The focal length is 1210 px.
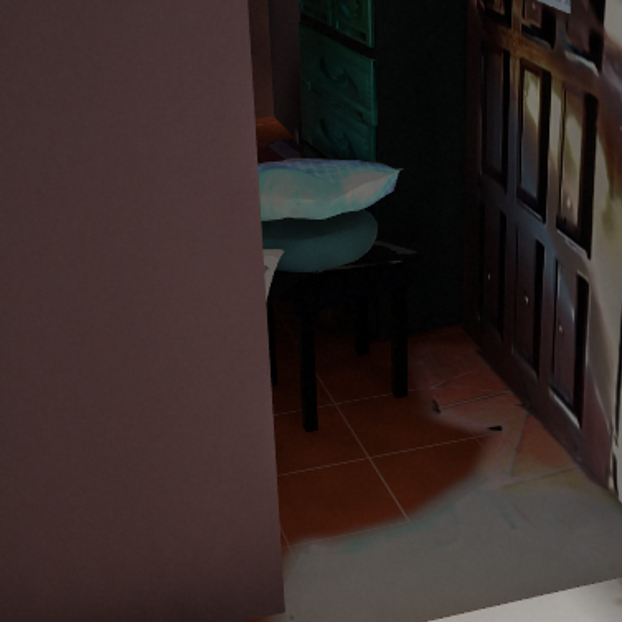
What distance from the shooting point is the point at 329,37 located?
3.681m

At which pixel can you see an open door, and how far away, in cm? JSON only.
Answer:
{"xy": [599, 248], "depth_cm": 284.4}

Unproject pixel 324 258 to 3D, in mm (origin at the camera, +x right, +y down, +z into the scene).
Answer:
(35, -139, 3182)

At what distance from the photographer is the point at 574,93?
284.0 centimetres

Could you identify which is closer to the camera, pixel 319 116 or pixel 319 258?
pixel 319 258

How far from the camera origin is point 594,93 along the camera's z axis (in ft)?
9.019

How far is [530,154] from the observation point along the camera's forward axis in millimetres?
3124

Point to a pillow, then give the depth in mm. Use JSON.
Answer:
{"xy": [342, 193], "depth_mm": 3129}

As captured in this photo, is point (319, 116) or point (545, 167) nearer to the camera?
point (545, 167)

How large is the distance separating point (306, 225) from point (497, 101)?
61.3cm

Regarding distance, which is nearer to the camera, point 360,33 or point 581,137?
point 581,137

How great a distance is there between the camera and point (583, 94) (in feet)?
9.194

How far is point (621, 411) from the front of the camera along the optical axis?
2.871 m

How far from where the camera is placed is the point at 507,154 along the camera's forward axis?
3.262 m

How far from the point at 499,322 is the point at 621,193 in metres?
0.864

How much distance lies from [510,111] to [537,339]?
61.0 centimetres

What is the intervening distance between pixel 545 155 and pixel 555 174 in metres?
0.064

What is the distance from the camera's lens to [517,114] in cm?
316.2

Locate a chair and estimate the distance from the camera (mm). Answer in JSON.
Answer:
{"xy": [320, 289], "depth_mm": 3217}

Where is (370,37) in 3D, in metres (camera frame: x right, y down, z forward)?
(0.165, -0.762, 3.384)
